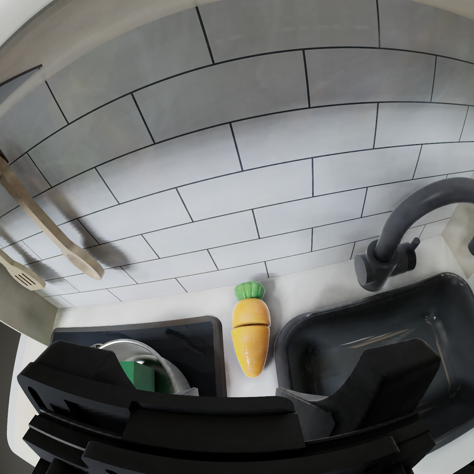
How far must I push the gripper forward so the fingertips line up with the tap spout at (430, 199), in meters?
0.026m.
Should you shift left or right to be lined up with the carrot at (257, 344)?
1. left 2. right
2
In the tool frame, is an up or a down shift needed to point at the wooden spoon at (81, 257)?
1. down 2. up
2
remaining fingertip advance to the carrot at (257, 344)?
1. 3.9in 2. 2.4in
2
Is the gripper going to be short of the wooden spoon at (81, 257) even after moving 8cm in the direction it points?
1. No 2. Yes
1
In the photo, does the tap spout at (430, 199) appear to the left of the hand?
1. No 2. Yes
1
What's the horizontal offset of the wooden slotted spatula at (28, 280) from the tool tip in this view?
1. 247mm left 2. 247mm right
1
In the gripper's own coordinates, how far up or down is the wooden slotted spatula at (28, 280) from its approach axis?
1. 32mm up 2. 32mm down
1
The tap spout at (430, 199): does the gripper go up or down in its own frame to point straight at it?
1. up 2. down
1
